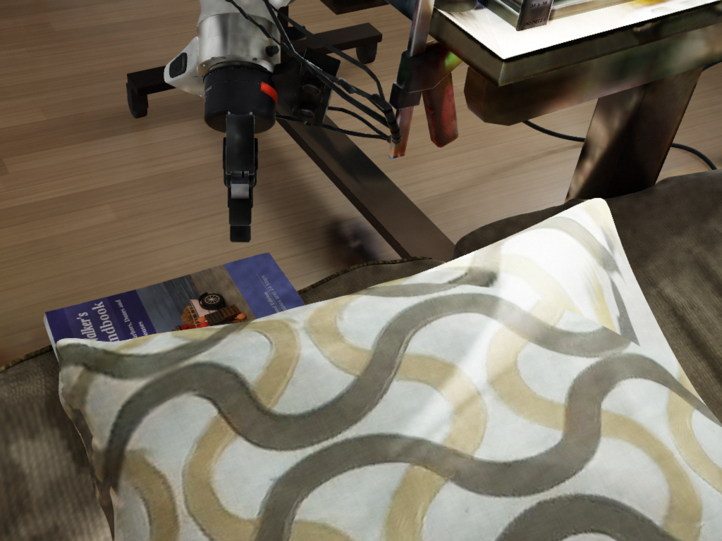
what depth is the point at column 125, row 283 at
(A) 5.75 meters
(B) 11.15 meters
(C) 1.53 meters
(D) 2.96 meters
C
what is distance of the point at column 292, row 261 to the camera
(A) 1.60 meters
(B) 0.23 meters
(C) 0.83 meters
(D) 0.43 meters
A
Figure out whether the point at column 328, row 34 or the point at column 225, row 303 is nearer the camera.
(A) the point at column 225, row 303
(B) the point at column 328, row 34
A
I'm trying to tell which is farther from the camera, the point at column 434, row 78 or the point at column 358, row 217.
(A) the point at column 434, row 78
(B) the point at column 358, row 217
B
